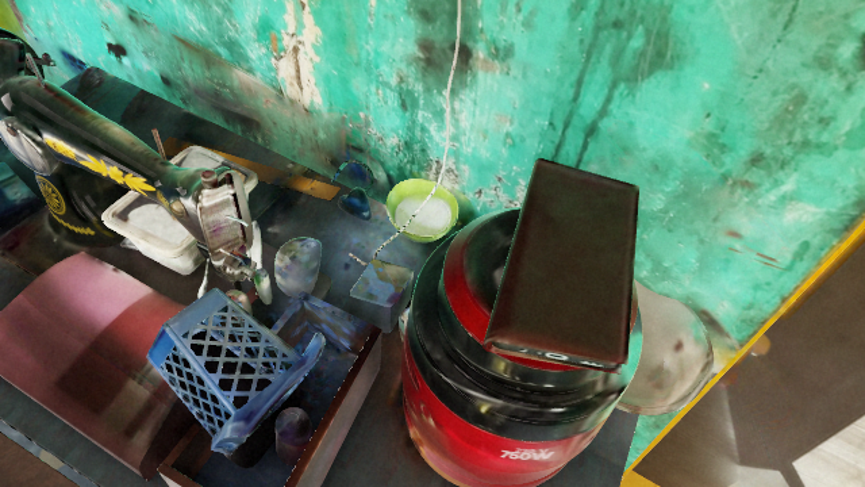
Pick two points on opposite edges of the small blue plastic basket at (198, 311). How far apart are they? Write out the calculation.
Physical span ~ 11.7 cm
Edge pixels: (183, 309), (280, 405)
Apparent span = sqrt((280 - 183)**2 + (405 - 309)**2) = 136 px
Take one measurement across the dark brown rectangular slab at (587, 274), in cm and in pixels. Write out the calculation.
Physical span ~ 9.1 cm
Edge pixels: (508, 252), (632, 287)
Apparent span = sqrt((632 - 508)**2 + (287 - 252)**2) = 129 px
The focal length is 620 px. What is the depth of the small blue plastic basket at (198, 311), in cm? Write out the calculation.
Distance = focal length * physical span / apparent span = 620 * 11.7 / 136 = 53.3 cm
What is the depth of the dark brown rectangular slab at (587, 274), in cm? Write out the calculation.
Distance = focal length * physical span / apparent span = 620 * 9.1 / 129 = 43.7 cm
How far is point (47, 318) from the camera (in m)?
0.654
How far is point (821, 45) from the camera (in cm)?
48.7
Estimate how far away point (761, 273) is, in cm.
65.2
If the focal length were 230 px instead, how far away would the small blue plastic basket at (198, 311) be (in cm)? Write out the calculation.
Distance = focal length * physical span / apparent span = 230 * 11.7 / 136 = 19.8 cm
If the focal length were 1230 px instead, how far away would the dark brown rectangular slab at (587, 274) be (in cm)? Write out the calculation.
Distance = focal length * physical span / apparent span = 1230 * 9.1 / 129 = 86.8 cm
